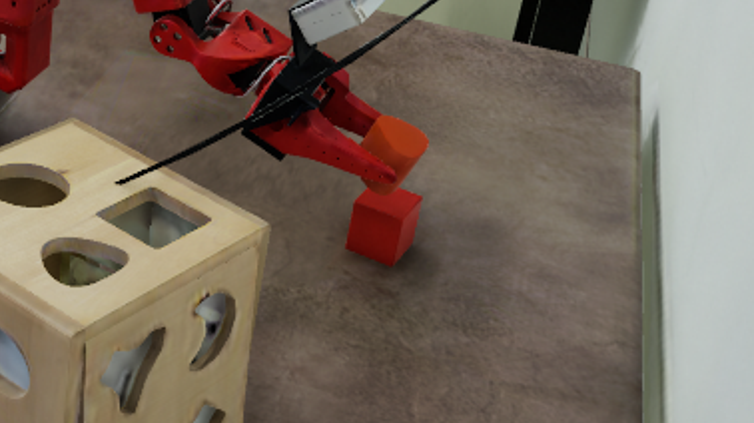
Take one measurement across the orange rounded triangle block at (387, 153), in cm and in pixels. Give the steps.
Actual size ≈ 3.6 cm
Edge pixels: (365, 137), (410, 171)
Apparent size = √((410 − 365)² + (171 − 137)²) = 56 px
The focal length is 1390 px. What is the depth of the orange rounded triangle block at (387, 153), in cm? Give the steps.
Depth = focal length × actual size / apparent size = 1390 × 3.6 / 56 = 89.4 cm
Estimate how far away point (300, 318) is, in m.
0.864
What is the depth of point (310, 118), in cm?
84.0
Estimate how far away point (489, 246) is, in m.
0.970
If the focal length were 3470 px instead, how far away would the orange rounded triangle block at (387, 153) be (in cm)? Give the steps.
Depth = focal length × actual size / apparent size = 3470 × 3.6 / 56 = 223.1 cm
